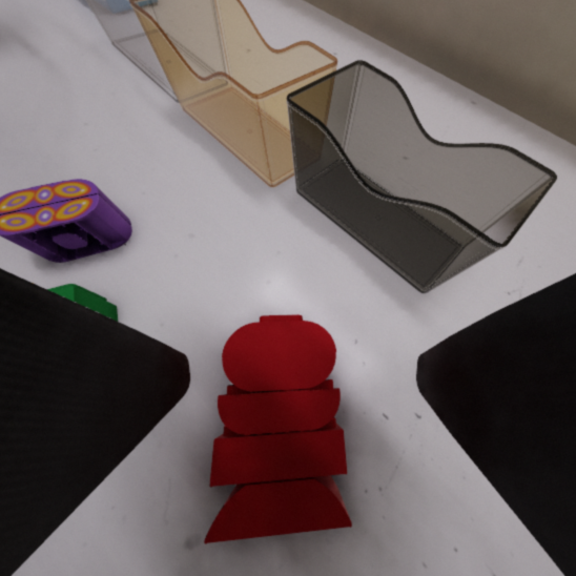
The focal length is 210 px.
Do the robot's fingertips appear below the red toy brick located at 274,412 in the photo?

No.

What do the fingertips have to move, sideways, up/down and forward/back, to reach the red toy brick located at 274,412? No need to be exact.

It needs 0.02 m to the left, 0.05 m down and 0.02 m forward.

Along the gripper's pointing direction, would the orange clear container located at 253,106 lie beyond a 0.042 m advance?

Yes.

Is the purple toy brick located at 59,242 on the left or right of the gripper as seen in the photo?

Hmm, left.

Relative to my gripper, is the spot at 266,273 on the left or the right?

For the spot at 266,273, it's left.

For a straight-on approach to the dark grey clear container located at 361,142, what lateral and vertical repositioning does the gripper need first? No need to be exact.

Slide 0.05 m to the right and 0.13 m up.

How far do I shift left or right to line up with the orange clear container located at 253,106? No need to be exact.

0.04 m to the left, roughly.

